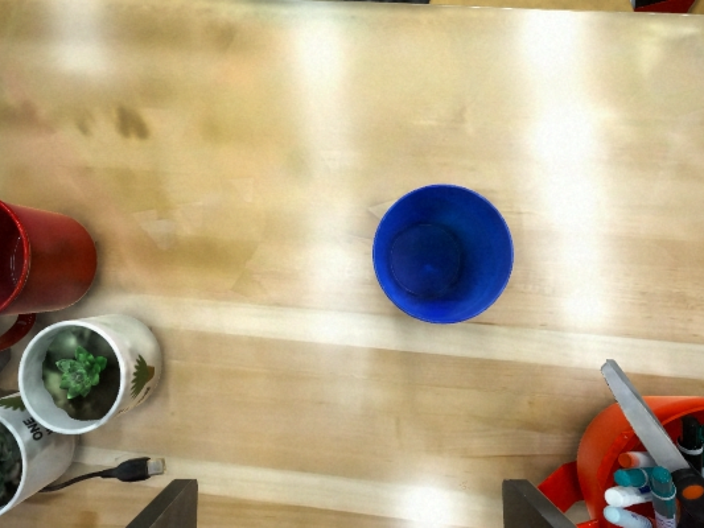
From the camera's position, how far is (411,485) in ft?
1.113

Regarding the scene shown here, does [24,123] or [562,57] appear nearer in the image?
[562,57]

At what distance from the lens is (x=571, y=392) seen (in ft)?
1.096

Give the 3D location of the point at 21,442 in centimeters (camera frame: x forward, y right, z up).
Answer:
(30.1, -23.4, -12.7)

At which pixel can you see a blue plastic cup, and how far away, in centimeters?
[451,227], 33.0 centimeters

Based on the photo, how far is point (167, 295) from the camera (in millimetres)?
356

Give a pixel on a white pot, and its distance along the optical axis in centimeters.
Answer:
(95, 374), 30.9 centimeters

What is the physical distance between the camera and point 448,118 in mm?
346

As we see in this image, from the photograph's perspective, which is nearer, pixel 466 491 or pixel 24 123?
pixel 466 491

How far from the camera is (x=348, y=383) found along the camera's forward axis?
345 mm

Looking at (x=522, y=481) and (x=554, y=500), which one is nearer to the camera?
(x=522, y=481)

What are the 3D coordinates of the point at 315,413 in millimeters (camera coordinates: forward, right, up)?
(345, -30, -121)

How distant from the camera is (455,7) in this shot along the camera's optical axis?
1.144ft

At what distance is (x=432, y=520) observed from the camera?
1.107 ft

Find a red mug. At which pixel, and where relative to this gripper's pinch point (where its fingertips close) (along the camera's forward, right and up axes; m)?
(15,243), offset (0.228, -0.285, 0.089)

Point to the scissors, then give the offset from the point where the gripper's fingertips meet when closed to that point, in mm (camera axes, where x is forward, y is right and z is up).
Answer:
[638,415], offset (104, 156, -10)

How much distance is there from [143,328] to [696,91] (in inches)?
18.64

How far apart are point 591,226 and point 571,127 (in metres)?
0.079

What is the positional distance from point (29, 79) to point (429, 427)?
44.8 centimetres

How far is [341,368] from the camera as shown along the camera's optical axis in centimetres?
34.5

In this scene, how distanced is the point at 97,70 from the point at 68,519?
38.0 cm
